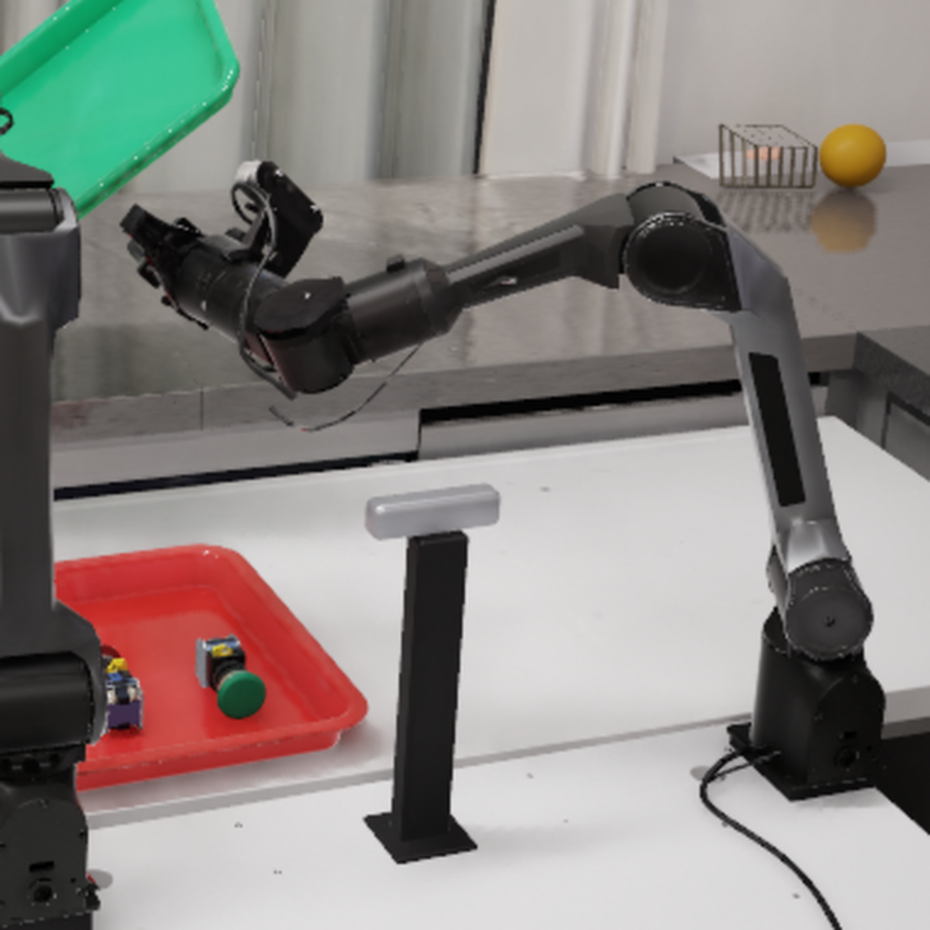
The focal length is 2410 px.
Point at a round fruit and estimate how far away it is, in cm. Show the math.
Location: (852, 165)
Opposite edges: (829, 178), (875, 132)
Size in pixels = √((875 - 829)² + (178 - 132)²) = 65 px
Physical size ≈ 7.4 cm
Distance from the camera = focal length × physical size / size in pixels = 2410 × 7.4 / 65 = 274.4 cm
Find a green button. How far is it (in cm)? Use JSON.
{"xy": [241, 701], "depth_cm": 174.8}
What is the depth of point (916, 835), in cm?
166.3
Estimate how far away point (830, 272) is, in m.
2.518
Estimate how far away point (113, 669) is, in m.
1.757
